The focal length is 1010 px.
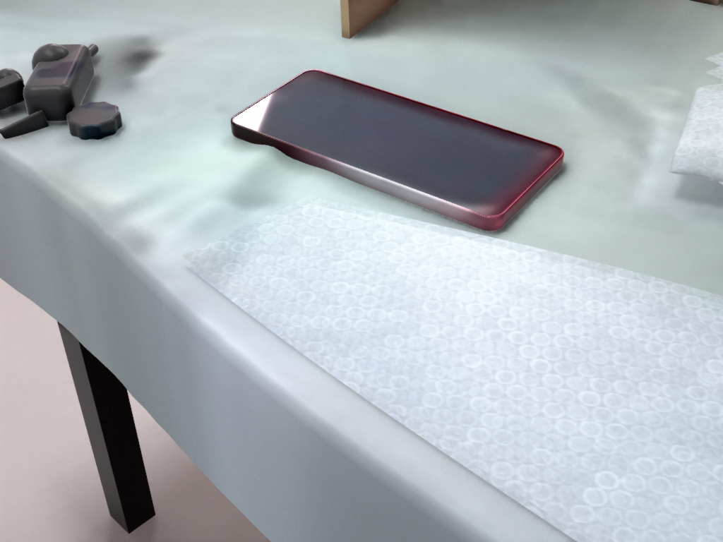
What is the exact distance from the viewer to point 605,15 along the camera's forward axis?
674 mm

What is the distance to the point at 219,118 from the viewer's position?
1.881 feet

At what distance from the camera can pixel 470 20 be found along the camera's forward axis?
0.671 metres

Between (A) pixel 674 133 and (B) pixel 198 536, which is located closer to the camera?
(A) pixel 674 133

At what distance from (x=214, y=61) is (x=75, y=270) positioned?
0.556 ft

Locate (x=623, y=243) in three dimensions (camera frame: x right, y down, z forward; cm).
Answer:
(12.3, -1.3, 47.4)

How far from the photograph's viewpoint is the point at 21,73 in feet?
2.042

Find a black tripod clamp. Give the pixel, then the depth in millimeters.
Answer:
(61, 87), 560 millimeters

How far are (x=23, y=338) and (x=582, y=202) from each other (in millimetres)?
885

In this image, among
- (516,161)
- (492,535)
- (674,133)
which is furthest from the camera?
(674,133)

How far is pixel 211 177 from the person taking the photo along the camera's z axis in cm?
52.0

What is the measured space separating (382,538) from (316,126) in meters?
0.242

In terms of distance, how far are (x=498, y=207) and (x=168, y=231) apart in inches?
6.27

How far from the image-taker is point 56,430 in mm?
1091

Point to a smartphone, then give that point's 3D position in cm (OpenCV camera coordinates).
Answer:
(311, 123), at (-2.7, -8.1, 55.0)

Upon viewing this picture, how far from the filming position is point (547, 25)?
66.3 cm

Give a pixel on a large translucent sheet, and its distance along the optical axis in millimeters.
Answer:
(397, 306), 432 millimeters

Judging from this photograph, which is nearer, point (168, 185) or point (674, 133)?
point (168, 185)

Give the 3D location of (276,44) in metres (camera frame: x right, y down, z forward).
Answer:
(-0.055, -0.145, 0.647)

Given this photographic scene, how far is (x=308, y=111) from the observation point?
0.561 meters
